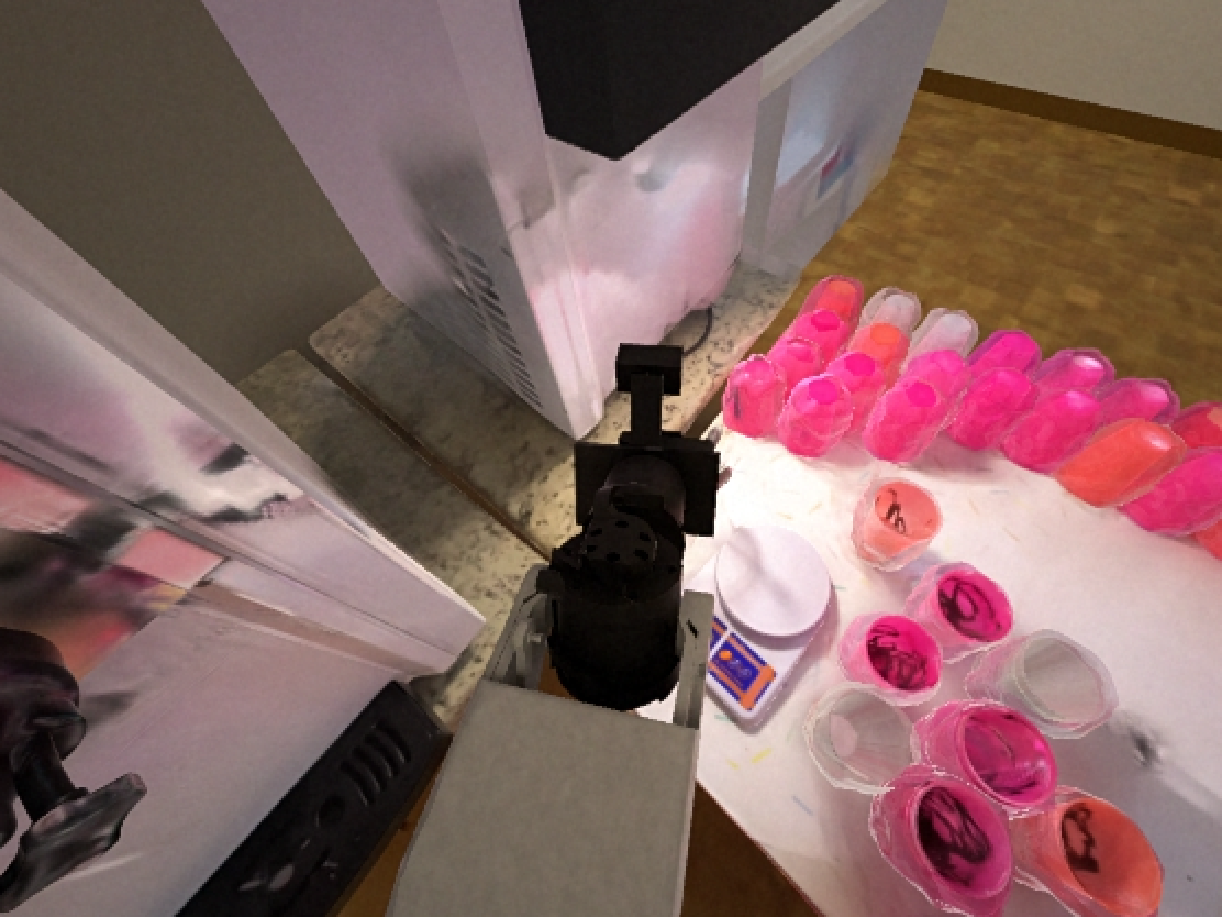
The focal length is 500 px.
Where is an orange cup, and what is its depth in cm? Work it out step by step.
Position in the image: (1104, 887)
Edges: (1062, 903), (1119, 809)
Size in the image = sqrt((1119 - 1062)**2 + (903 - 809)**2) = 110 px
Real size ~ 9.1 cm
Distance from the camera = focal length * real size / size in the image = 500 * 9.1 / 110 = 41.4 cm
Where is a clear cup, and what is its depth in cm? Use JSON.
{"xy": [1062, 687], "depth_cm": 51.4}
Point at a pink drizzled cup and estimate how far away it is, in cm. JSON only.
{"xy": [998, 755], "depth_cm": 49.5}
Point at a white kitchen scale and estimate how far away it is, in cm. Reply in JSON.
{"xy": [776, 564], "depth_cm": 64.3}
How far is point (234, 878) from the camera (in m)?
0.45
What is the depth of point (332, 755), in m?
0.50
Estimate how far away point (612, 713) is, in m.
0.19
